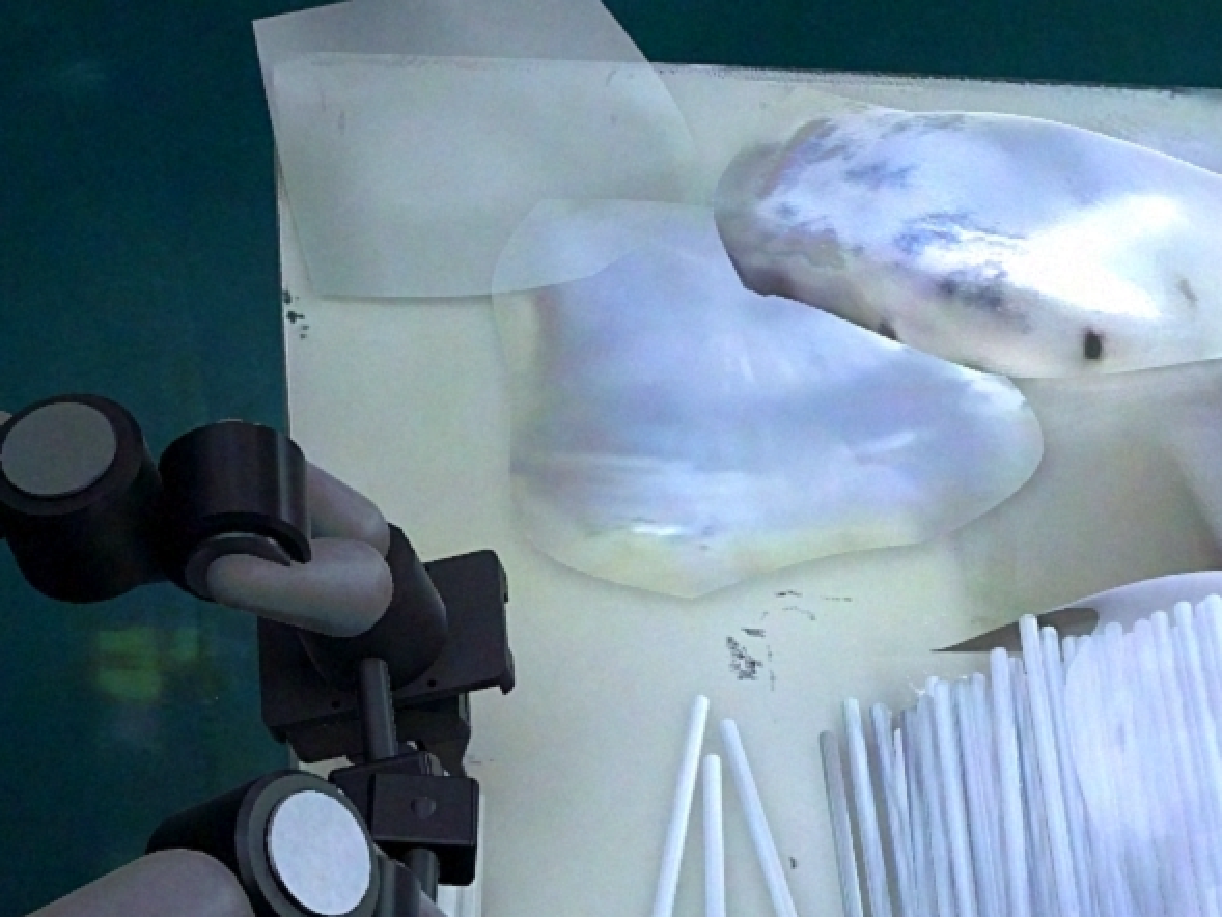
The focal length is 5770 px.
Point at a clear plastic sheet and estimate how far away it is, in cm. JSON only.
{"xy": [525, 142], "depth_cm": 278.2}
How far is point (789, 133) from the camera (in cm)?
281.4
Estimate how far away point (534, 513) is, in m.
2.560
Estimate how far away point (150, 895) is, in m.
1.921
